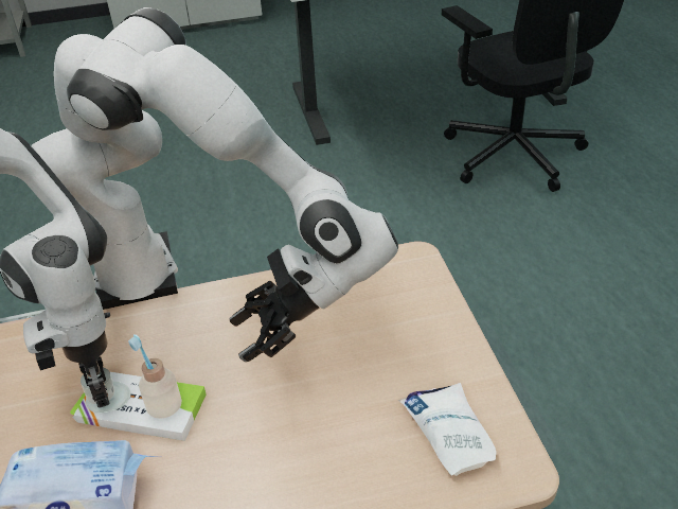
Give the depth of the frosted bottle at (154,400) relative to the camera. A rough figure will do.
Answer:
4 ft
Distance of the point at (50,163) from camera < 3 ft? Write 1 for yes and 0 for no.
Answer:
0
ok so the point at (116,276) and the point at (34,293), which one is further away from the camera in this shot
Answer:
The point at (116,276)
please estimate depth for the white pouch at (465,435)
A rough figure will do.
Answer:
4 ft
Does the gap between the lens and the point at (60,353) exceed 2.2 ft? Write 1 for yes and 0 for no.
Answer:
1
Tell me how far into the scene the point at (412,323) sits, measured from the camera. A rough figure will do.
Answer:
5 ft
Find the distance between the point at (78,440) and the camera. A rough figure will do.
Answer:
4 ft
